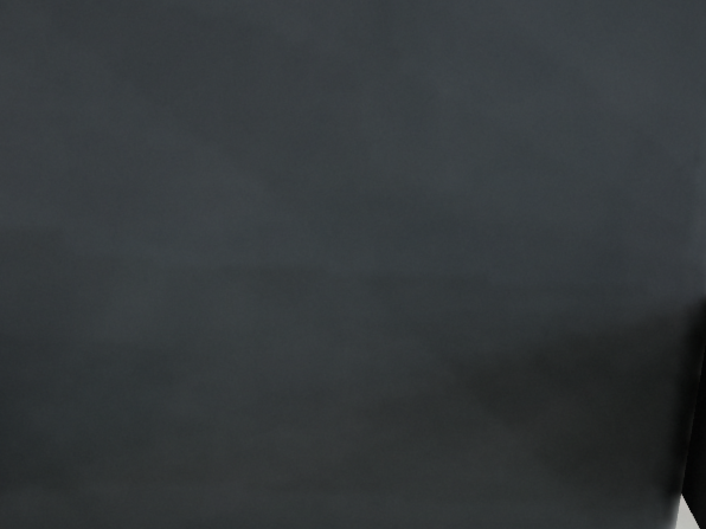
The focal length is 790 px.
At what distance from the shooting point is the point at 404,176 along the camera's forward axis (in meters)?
0.065

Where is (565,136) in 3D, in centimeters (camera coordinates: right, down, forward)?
(1.7, -1.0, 6.3)

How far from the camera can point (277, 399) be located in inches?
2.82

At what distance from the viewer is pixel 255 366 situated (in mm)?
70

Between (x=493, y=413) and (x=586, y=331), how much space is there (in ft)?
0.037

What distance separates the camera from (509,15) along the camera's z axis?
60 mm

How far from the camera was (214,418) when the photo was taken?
0.072 metres

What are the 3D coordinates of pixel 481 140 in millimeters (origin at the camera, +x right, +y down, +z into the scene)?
(10, -10, 63)

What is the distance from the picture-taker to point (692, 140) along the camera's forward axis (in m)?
0.063

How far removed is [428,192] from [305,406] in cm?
2.3

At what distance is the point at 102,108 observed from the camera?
0.207 ft

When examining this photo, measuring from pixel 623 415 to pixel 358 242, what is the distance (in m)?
0.029

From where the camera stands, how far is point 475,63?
62mm

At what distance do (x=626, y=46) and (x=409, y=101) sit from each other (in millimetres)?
17

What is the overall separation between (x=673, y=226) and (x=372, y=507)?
0.037 metres

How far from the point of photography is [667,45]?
0.200ft

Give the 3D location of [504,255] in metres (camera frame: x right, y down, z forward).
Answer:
(0.013, -0.001, 0.067)
